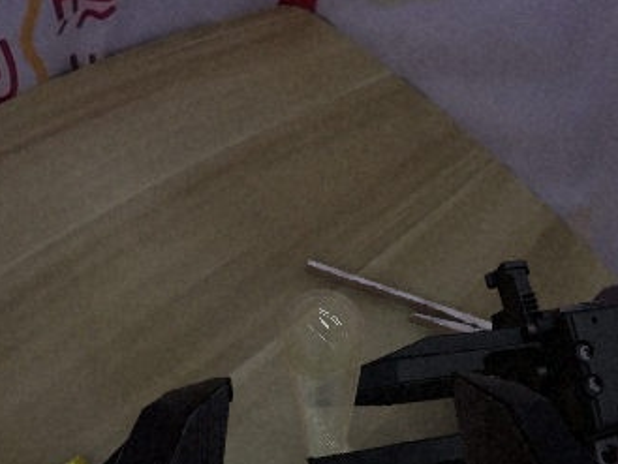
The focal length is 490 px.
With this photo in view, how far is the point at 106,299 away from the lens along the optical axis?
0.900ft

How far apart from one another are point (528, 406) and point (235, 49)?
0.45m

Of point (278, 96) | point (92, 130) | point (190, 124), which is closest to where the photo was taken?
point (92, 130)

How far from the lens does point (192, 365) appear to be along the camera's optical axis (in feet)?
0.87

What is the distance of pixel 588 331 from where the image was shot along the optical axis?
0.12 metres

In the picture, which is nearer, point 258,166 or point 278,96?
point 258,166

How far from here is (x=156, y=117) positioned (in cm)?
37.1

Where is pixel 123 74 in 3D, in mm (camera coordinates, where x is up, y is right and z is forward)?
(141, -163, 393)

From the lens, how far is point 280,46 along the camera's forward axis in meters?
0.47

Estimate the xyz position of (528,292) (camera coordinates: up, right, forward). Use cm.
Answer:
(-2.1, 8.1, 16.5)

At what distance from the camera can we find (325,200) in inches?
14.25

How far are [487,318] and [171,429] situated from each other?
31.5cm

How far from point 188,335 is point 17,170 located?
182mm

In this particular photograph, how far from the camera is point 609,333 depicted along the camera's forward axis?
11.5 centimetres

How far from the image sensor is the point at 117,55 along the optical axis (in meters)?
0.41

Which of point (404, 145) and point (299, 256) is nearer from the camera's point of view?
point (299, 256)

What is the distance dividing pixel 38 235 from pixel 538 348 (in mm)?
293

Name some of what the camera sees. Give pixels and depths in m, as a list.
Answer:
- wooden test tube holder (444,322): 0.311 m
- clear test tube (331,354): 0.066 m
